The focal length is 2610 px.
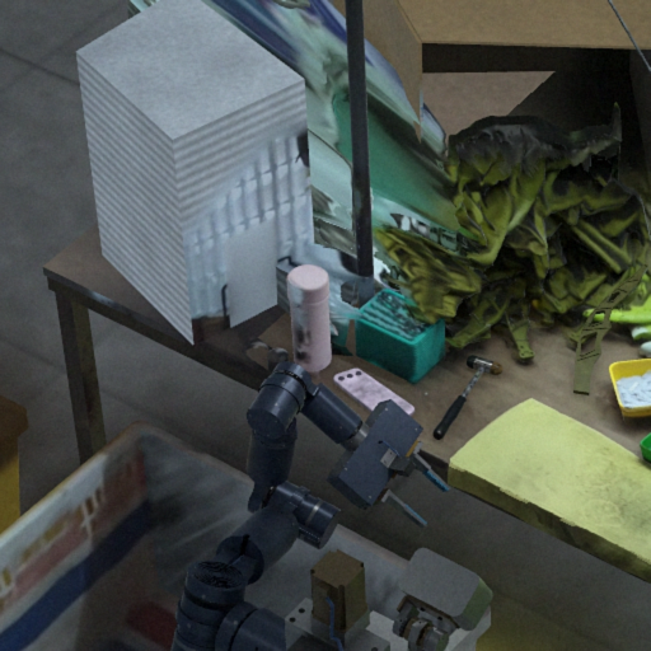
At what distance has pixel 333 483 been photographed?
4.081m

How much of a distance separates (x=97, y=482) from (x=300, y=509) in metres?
0.732

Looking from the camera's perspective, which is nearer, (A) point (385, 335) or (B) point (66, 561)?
(A) point (385, 335)

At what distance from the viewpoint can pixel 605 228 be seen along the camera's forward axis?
468.6cm

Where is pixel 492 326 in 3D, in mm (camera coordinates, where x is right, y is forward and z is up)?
(294, 4602, -1)

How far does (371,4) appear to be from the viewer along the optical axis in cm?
480.6

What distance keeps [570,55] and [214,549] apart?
1205 mm

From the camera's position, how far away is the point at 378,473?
4.083 m

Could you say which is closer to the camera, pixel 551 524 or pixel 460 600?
pixel 460 600

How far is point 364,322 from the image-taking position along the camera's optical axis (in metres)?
4.515

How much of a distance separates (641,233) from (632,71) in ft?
1.764

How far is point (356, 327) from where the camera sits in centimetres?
453.7

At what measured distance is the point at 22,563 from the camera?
15.541 feet

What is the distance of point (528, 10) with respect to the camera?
4.594 metres

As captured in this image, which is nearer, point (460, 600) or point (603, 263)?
point (460, 600)

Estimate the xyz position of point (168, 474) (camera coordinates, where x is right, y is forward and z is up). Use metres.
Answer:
(-0.294, 4.899, -0.280)

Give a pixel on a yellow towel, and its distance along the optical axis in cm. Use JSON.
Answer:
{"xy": [591, 476], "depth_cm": 433.5}

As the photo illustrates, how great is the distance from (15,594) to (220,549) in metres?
0.820
